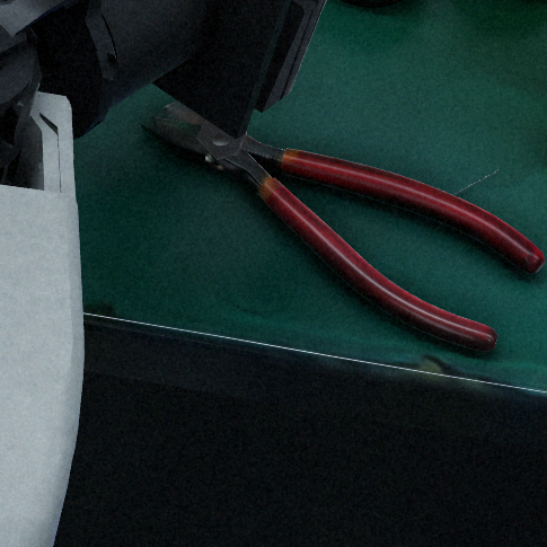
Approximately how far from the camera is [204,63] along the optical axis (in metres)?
0.884

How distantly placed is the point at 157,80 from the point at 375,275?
0.386 feet

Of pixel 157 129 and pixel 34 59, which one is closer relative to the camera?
pixel 34 59

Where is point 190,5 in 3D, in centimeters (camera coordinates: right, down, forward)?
(-2.8, -8.9, 86.0)

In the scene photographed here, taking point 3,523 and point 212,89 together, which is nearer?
point 3,523

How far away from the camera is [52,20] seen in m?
0.824

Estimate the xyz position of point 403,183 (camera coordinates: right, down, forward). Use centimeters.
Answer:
(4.9, -3.4, 97.7)

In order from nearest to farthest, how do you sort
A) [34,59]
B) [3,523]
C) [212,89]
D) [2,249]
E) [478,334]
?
[3,523] → [2,249] → [34,59] → [212,89] → [478,334]

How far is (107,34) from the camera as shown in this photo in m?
0.823

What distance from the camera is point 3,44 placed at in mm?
781

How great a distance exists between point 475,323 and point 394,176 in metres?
0.068

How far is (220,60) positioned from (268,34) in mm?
25

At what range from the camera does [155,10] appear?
0.846m

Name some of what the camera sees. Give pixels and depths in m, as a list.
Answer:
- pliers [422, 201]: 0.975 m

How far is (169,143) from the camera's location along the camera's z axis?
98.8 centimetres

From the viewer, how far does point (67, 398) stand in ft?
2.332

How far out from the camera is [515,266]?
971 mm

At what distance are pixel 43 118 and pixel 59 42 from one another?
26 millimetres
